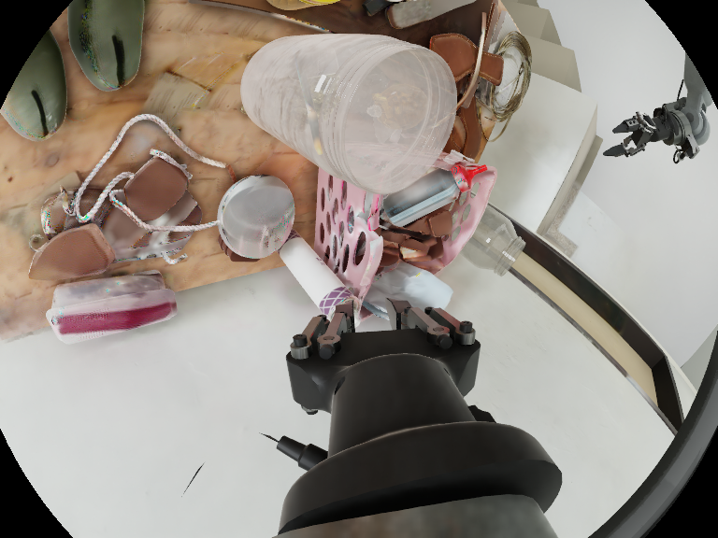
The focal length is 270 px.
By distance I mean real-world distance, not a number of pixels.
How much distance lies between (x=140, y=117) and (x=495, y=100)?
2.246 ft

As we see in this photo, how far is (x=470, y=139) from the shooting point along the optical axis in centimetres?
57.2

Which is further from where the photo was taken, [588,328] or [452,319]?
[588,328]

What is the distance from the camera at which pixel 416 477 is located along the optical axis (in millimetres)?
31

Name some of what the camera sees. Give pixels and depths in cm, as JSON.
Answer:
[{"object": "grey round lid", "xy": [267, 200], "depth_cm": 32.7}, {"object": "white twisted rope", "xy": [93, 209], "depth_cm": 16.5}, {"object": "brown pointed slab", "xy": [94, 250], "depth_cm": 20.2}, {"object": "large clear plastic jar", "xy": [337, 81], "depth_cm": 13.3}, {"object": "clear box", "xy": [149, 280], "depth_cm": 27.4}, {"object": "pink plastic basket", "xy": [366, 273], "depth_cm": 32.1}]

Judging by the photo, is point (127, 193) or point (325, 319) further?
point (127, 193)

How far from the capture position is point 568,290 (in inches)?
45.00

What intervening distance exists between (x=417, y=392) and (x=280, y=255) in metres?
0.363

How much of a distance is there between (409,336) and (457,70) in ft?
1.443

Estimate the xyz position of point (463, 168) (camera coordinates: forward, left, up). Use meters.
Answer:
(0.324, -0.138, 0.133)

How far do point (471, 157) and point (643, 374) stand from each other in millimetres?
1376

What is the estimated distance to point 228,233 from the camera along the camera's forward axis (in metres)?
0.291

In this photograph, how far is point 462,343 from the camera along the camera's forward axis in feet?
0.381

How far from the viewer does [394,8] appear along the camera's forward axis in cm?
21.6

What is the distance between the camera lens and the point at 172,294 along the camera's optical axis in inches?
10.96

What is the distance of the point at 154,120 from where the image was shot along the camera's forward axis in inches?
7.17

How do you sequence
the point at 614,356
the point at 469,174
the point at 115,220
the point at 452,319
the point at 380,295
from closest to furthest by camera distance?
the point at 452,319, the point at 115,220, the point at 469,174, the point at 380,295, the point at 614,356

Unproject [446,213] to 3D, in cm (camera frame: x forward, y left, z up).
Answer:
(49.2, -16.7, 10.6)
